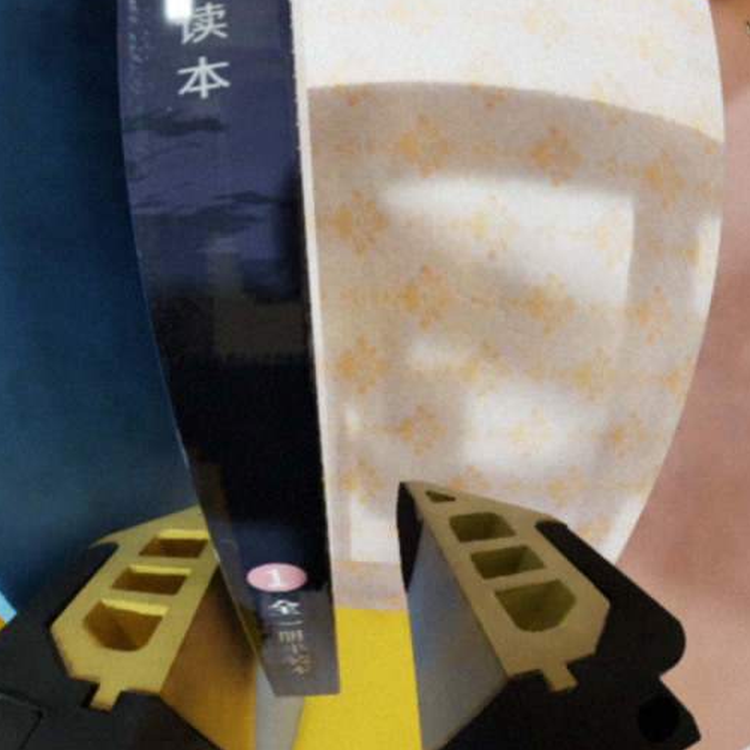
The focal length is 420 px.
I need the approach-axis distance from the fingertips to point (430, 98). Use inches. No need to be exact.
12 inches
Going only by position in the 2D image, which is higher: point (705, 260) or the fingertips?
point (705, 260)
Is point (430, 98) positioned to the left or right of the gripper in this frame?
right
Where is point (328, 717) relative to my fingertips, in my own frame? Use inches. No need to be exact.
0 inches right, 11 inches down and 1 inch forward
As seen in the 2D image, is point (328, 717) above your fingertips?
no
